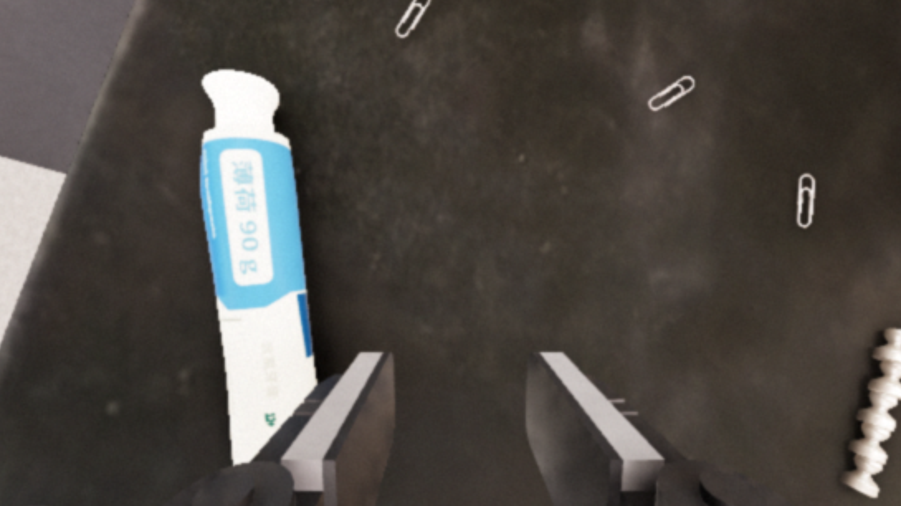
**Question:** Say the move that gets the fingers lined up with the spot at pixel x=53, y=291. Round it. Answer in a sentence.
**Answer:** Move the gripper 8in left and 0in up.

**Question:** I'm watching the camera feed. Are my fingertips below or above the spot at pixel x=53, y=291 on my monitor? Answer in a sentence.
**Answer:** In the 2D image, the fingertips are below the spot at pixel x=53, y=291.

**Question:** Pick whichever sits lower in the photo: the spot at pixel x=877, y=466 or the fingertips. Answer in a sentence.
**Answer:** In the photo, the spot at pixel x=877, y=466 appears lower than the fingertips.

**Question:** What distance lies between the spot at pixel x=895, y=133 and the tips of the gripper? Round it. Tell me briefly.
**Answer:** Estimated at 10in.

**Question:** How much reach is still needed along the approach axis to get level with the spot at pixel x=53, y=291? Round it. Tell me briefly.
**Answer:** 4in or so.

